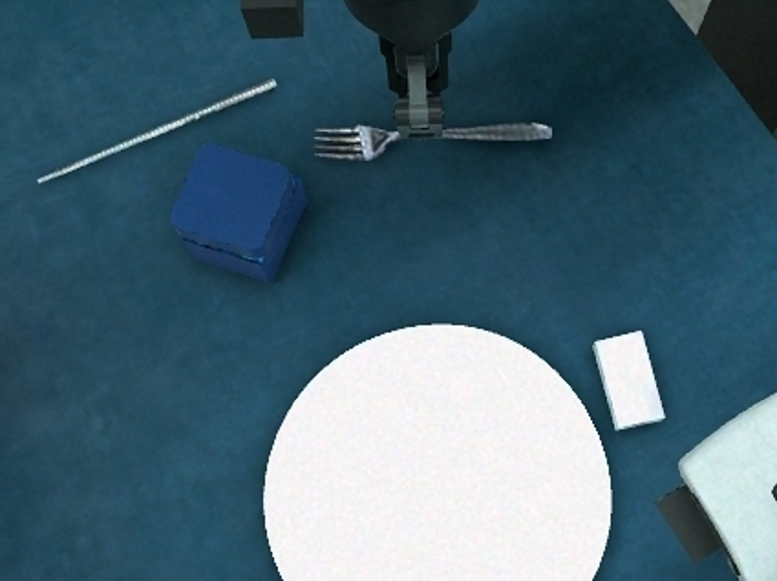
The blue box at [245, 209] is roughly 78 millimeters across.
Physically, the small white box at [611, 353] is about 58 millimeters in length.
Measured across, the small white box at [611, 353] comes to 33 millimeters.
